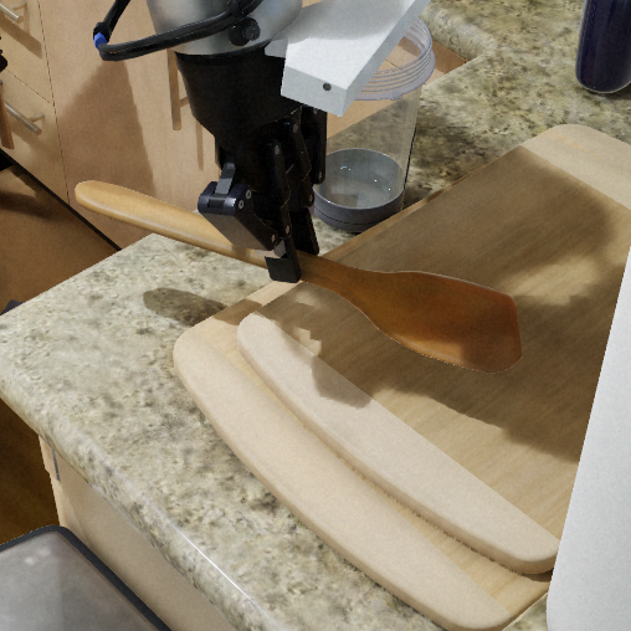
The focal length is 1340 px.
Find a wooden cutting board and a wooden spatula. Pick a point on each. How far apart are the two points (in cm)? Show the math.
Wooden cutting board: pixel (452, 571), depth ≈ 81.5 cm
Wooden spatula: pixel (470, 327), depth ≈ 86.7 cm
Offset in the image plane ≈ 15.0 cm
Depth offset = 86.7 - 81.5 = 5.2 cm
Total distance = √(offset in the image plane² + depth offset²) = √(15.0² + 5.2²) = 15.9 cm
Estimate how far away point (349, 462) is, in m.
0.87
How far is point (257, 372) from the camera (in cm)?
91.6
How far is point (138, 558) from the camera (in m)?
1.02
